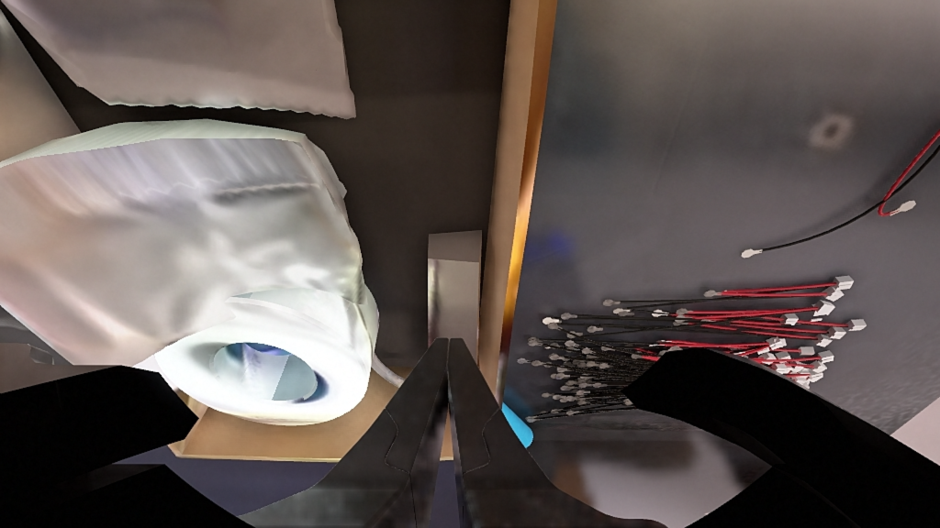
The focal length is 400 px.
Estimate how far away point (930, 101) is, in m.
0.121
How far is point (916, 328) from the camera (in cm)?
18.7
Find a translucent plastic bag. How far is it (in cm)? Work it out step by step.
Location: (242, 196)
Edges: (141, 122), (195, 333)
Span in the image = √((195 − 141)² + (333 − 122)²) = 218 px
Actual span ≈ 5.5 cm
Distance = focal length × actual span ÷ span in the image = 400 × 5.5 ÷ 218 = 10.1 cm
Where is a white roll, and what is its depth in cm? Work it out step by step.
Location: (293, 348)
Edges: (158, 363), (373, 352)
Span in the image = √((373 − 158)² + (363 − 352)²) = 215 px
Actual span ≈ 6.9 cm
Distance = focal length × actual span ÷ span in the image = 400 × 6.9 ÷ 215 = 12.8 cm
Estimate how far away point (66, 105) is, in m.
0.109
